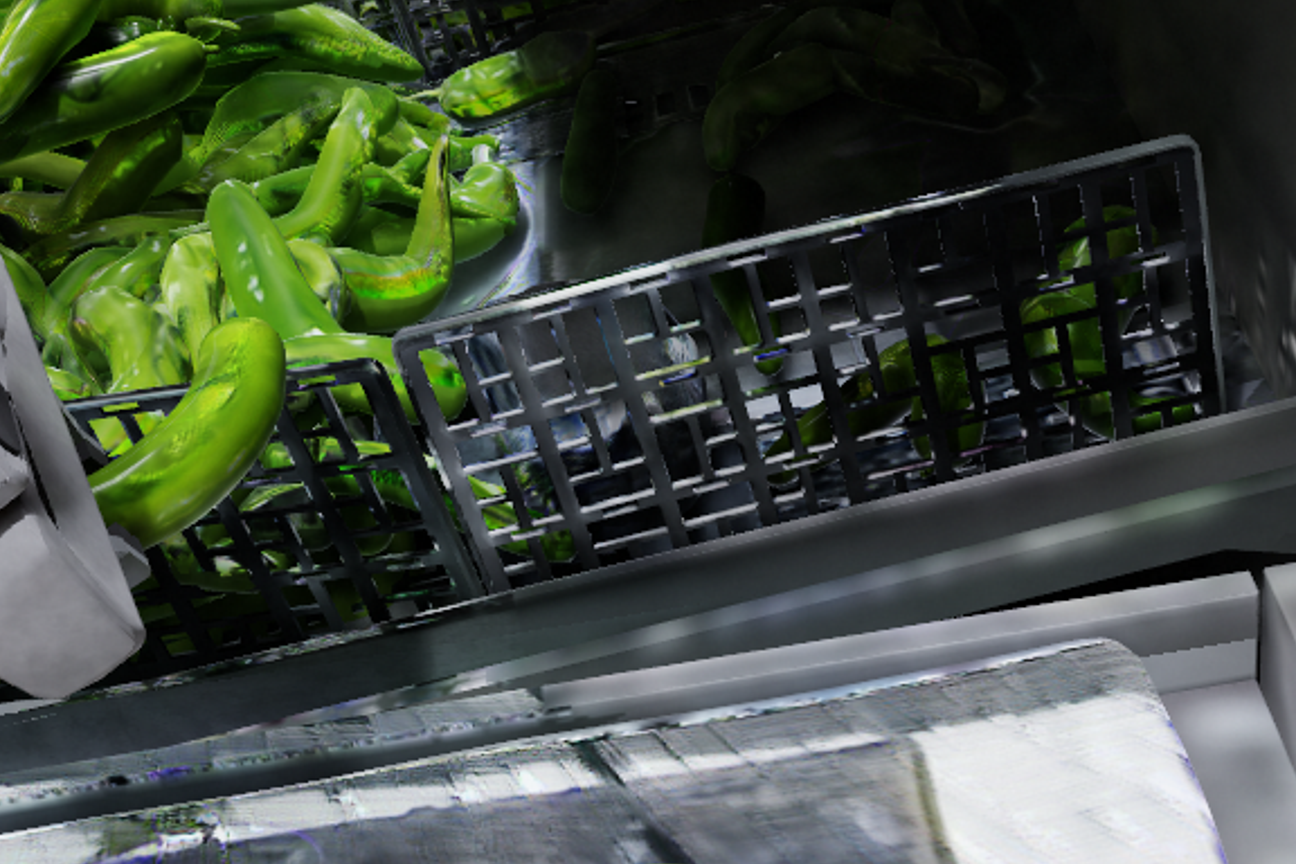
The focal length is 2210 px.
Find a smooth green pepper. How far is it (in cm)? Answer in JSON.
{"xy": [187, 437], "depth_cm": 79.8}
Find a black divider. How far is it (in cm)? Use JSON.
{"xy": [1027, 439], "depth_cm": 103.0}
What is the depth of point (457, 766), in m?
1.001
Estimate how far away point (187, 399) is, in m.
0.815
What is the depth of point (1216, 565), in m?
1.277
